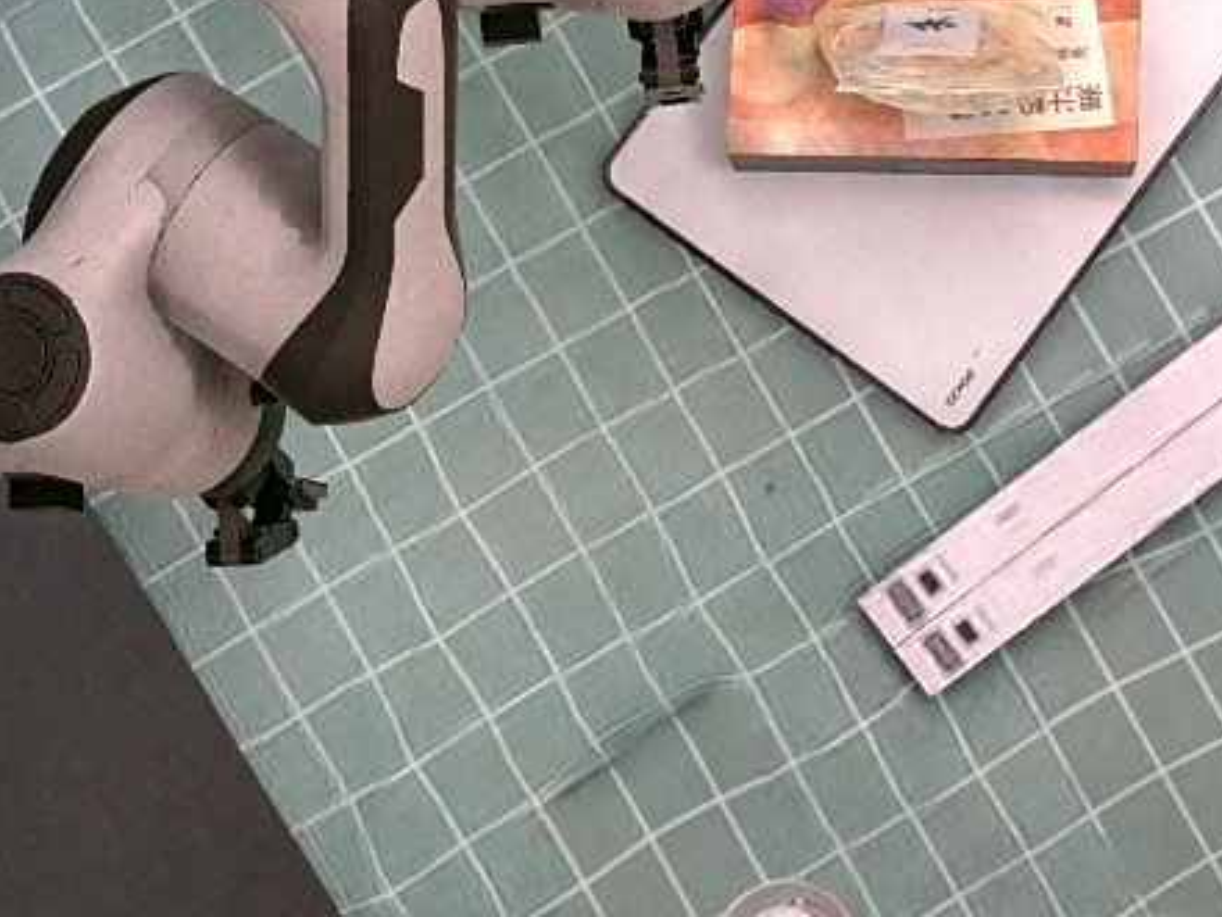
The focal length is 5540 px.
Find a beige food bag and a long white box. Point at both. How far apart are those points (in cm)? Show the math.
Beige food bag: at (1023, 62), depth ≈ 260.3 cm
Long white box: at (1015, 576), depth ≈ 269.4 cm
Offset across the image ≈ 24.7 cm
Depth offset = 269.4 - 260.3 = 9.1 cm
Straight-line distance = √(offset across the image² + depth offset²) = √(24.7² + 9.1²) = 26.3 cm
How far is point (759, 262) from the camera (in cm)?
273.0
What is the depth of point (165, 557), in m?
2.725
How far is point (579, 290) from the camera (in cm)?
273.8
